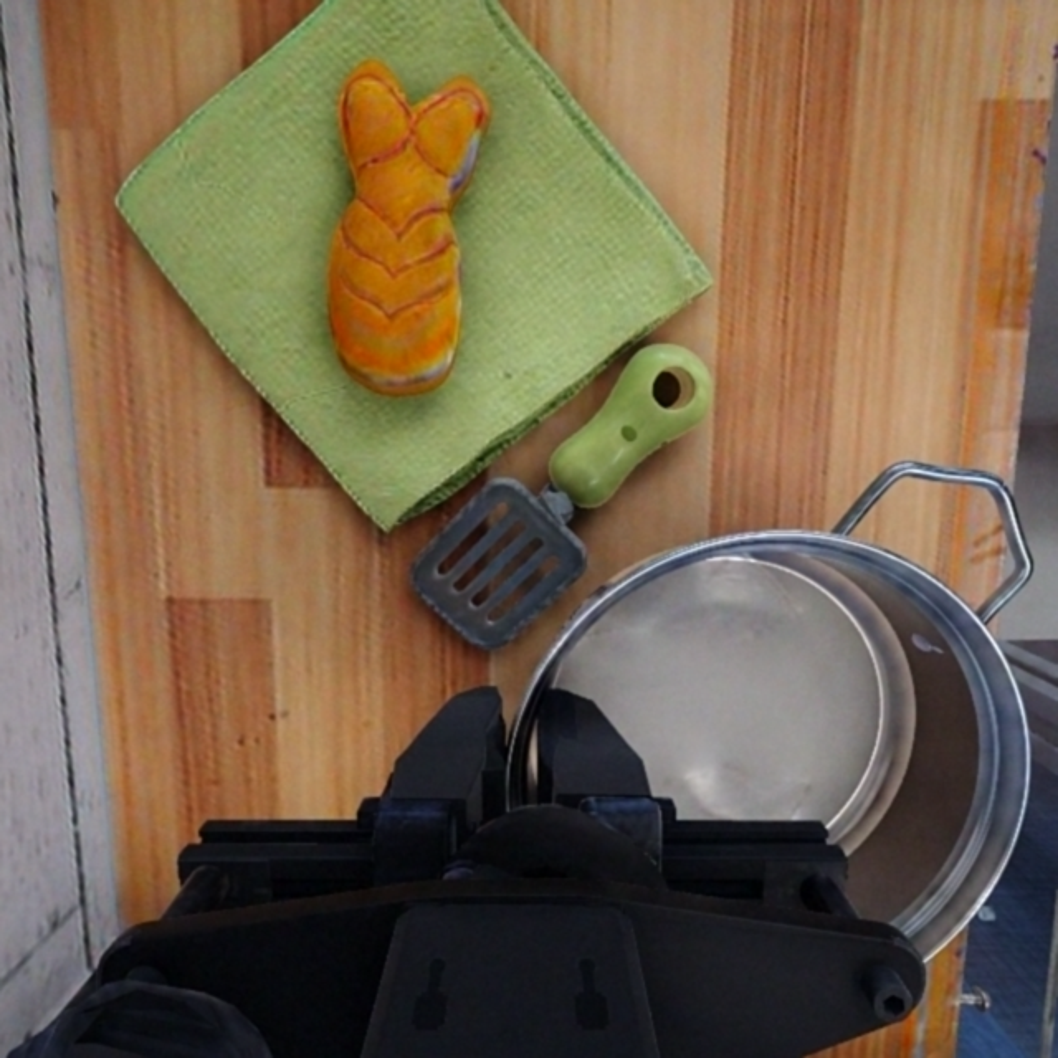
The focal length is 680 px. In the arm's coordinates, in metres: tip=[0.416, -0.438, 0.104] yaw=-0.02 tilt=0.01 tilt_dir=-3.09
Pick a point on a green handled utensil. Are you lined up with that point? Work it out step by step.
Green handled utensil: at (619, 432)
Going straight down, the gripper lands at: (526, 673)
Gap right in the picture ≈ 0.023 m
Gap up in the picture ≈ 0.067 m
Picture right, in the arm's axes = (cos(yaw), sin(yaw)) = (cos(-0.02), sin(-0.02)) = (1.000, -0.020)
Picture up, in the arm's axes = (-sin(yaw), cos(yaw)) = (0.020, 1.000)
Move = gap right · picture right + gap up · picture up = 0.023 · (1.000, -0.020) + 0.067 · (0.020, 1.000) = (0.024, 0.067) m
Target = tip + move = (0.416, -0.438) + (0.024, 0.067) = (0.440, -0.371) m
Length of the move = √(0.024² + 0.067²) = 0.071 m
Lined up (within 0.02 m)? 0.071 ≥ 0.02, so no
